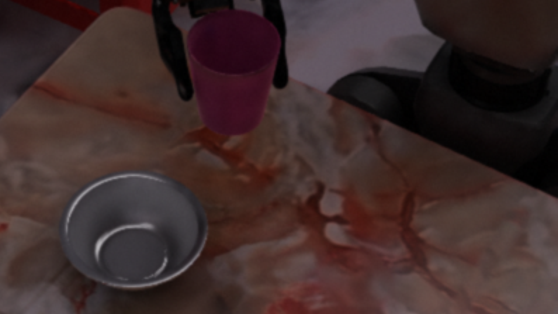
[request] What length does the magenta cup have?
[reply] 0.10 m.
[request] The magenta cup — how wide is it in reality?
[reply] 0.07 m.
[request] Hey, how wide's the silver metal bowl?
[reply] 0.13 m.
